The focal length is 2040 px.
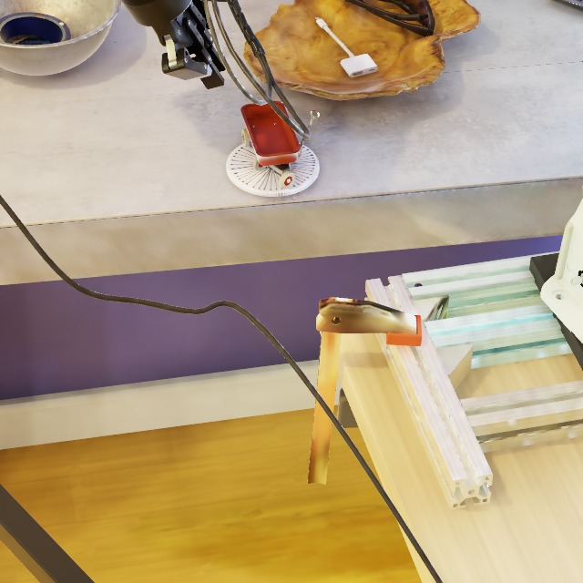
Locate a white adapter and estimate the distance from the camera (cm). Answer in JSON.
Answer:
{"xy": [368, 65], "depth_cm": 242.4}

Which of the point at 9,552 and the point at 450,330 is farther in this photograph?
the point at 9,552

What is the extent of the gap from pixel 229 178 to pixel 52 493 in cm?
85.1

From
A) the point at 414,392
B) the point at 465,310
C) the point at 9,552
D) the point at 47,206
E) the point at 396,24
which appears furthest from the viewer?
the point at 9,552

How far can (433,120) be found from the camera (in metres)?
2.374

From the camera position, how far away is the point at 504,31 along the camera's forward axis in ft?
8.267

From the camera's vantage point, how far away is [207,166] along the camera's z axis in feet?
7.548

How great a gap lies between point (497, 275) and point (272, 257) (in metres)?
0.334

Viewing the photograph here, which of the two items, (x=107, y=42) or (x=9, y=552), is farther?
(x=9, y=552)

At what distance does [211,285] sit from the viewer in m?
2.932

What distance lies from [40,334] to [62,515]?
262 millimetres

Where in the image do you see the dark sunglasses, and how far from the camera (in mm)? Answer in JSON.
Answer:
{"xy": [425, 13], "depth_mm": 2470}

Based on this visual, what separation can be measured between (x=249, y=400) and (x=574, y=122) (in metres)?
0.875

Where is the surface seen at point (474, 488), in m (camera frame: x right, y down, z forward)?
(0.166, 0.179, 1.853)

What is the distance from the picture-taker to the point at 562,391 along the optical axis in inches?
76.11

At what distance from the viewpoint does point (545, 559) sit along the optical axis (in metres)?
1.819

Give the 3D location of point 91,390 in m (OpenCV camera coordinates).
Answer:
(-0.295, 0.146, 3.015)

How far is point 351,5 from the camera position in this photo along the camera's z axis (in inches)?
98.19

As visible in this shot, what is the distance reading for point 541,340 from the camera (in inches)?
79.12
